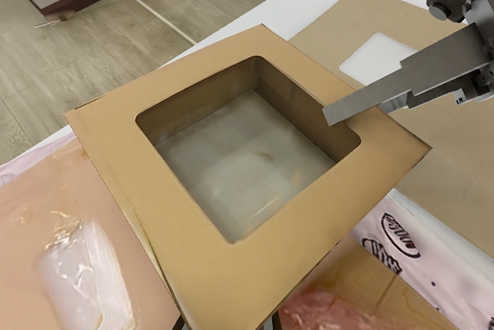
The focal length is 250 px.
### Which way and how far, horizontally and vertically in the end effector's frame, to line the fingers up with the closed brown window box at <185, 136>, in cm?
Move 2.7 centimetres left and 9.4 centimetres up.

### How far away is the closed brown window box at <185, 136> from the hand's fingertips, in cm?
Something like 10.0 centimetres.

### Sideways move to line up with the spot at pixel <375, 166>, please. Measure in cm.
Around 8.1 centimetres right.

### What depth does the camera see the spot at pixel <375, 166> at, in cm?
13.8 centimetres.

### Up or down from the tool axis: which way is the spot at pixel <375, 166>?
You'd move up.

